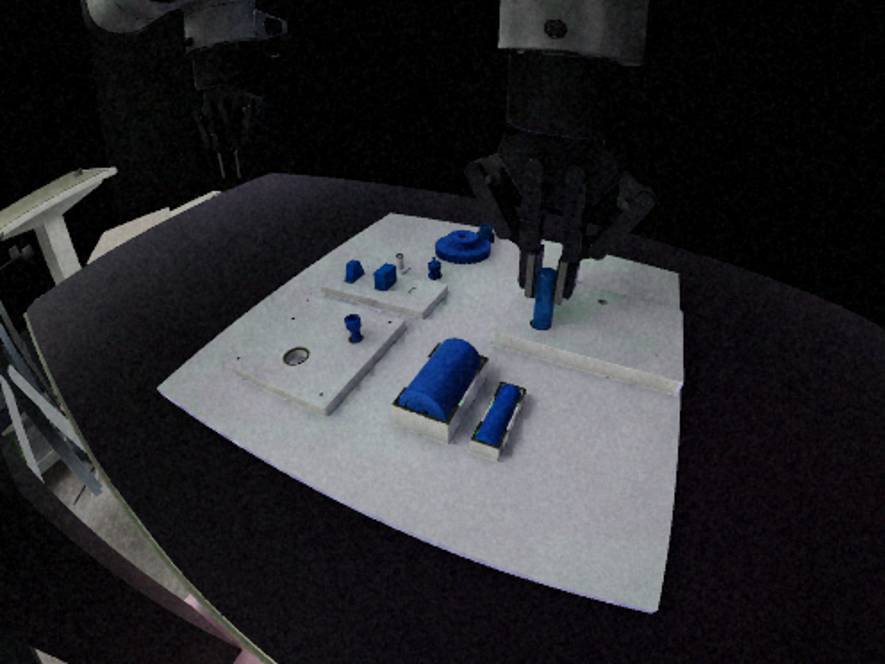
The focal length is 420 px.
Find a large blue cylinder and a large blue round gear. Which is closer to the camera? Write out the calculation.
Large blue cylinder: at (448, 381), depth ~ 25.2 cm
Large blue round gear: at (459, 249), depth ~ 43.5 cm
Compare the depths: 25.2 < 43.5
Closer to the camera: large blue cylinder
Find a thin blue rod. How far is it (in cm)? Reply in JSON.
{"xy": [491, 434], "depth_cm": 24.0}
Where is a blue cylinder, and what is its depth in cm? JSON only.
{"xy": [543, 311], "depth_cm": 31.4}
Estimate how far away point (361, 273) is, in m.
0.389
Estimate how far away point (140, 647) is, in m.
0.293
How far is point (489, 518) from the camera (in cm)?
21.2
